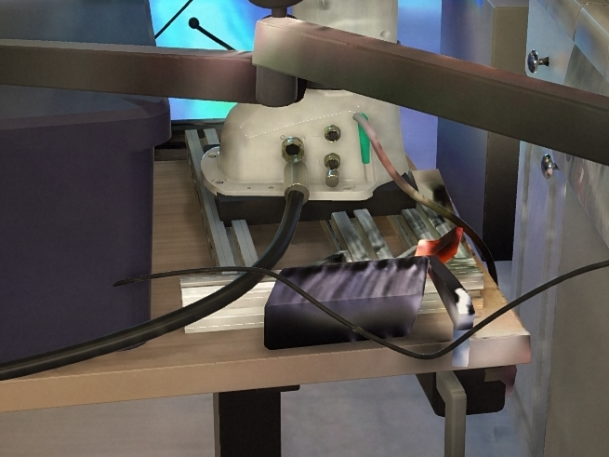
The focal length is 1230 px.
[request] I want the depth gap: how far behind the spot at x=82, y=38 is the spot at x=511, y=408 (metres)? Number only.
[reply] 0.88
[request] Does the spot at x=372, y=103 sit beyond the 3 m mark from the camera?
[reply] No
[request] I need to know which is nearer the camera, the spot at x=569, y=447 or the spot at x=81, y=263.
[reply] spot at x=81, y=263
